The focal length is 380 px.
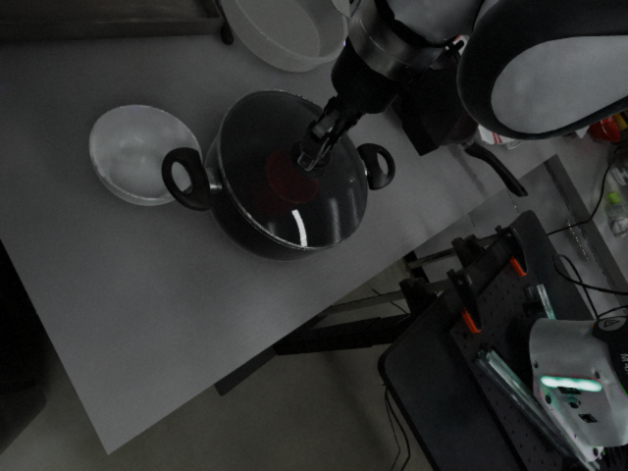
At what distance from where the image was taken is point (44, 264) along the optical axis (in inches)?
17.40

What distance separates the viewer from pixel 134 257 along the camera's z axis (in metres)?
0.496

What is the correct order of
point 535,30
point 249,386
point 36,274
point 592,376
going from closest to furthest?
point 535,30
point 36,274
point 592,376
point 249,386

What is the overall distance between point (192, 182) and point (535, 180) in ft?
4.460

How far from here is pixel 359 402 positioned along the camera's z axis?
166.0cm

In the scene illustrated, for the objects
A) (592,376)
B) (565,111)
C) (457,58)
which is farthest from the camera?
(592,376)

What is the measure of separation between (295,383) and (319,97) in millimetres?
1168

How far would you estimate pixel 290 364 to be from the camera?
1544mm

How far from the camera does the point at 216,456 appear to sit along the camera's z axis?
130.3 centimetres

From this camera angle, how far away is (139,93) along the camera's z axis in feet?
1.858

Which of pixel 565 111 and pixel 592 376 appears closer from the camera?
pixel 565 111

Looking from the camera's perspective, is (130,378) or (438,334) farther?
(438,334)

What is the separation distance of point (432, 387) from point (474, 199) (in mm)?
562

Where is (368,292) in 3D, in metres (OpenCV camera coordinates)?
(0.269, 0.283, 1.867)

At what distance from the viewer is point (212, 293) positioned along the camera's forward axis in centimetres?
53.5

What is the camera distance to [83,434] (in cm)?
113.4

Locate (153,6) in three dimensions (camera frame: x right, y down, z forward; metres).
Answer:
(-0.262, -0.375, 0.618)

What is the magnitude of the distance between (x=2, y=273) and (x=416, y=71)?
1335 millimetres

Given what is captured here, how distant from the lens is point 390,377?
1.666 feet

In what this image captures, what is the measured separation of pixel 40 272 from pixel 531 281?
2.667 ft

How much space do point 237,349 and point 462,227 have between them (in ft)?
4.609

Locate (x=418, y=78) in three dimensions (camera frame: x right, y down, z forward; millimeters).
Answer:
(101, -153, 366)

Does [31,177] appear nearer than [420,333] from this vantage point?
Yes
